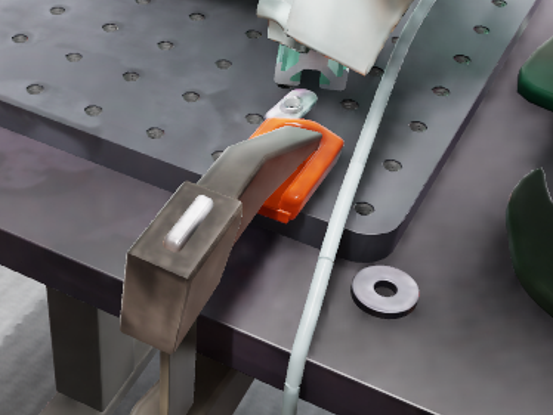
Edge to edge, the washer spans 0.8 inches.
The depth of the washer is 11.3 inches.
